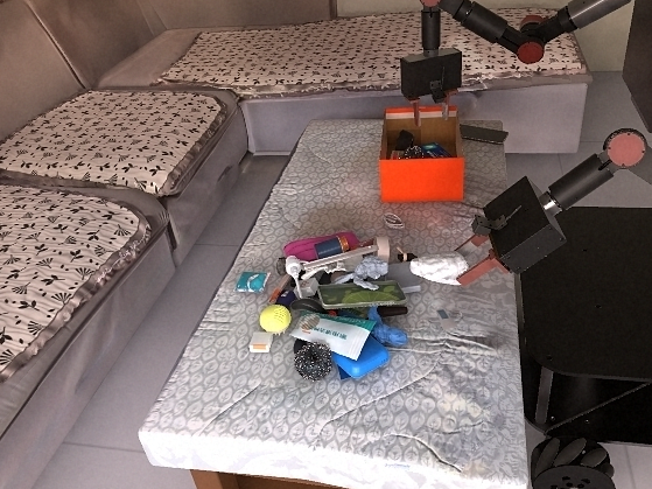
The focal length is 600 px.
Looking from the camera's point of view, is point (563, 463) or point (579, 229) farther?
point (579, 229)

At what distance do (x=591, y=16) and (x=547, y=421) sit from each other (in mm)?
874

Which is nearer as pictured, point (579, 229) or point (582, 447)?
point (582, 447)

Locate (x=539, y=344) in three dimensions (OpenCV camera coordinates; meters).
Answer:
(0.394, 0.185, 1.099)

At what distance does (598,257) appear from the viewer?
128.6cm

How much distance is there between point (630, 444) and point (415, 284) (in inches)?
19.72

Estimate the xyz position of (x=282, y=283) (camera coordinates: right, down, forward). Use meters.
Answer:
(-0.081, 0.073, 1.140)

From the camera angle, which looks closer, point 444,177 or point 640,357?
point 640,357

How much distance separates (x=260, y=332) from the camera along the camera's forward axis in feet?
3.404

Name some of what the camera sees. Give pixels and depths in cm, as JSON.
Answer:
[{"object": "blue plastic case", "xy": [372, 354], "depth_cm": 94.9}, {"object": "crumpled pale blue cloth", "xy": [373, 269], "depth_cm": 109.7}, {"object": "teal small packet", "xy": [254, 279], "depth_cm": 114.7}, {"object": "green rectangular case", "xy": [391, 291], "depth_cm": 108.0}, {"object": "blue glove", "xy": [392, 339], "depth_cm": 98.9}, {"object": "steel wool scourer", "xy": [317, 356], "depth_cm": 95.1}]

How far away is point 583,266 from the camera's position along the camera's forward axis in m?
1.266

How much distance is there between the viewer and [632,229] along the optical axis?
135.5 cm

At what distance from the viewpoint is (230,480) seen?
3.451 feet

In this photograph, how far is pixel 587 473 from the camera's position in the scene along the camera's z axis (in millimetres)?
1066

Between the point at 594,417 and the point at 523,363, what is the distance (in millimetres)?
180

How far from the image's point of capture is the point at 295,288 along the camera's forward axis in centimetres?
111.6

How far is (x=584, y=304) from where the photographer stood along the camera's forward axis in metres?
1.173

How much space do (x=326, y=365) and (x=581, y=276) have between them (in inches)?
24.71
